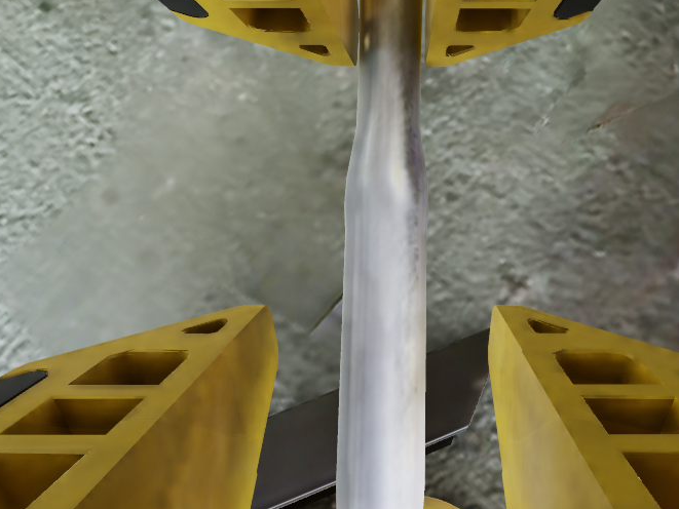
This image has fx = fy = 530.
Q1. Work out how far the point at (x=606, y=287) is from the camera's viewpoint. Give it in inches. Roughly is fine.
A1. around 8in

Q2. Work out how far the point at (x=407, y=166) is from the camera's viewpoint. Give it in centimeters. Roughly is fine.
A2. around 10cm

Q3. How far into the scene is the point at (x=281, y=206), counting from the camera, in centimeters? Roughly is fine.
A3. around 22cm

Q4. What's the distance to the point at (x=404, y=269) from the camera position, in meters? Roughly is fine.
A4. around 0.10m

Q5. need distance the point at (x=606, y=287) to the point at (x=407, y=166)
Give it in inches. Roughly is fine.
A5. around 5in

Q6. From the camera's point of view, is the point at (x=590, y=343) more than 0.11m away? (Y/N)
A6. N

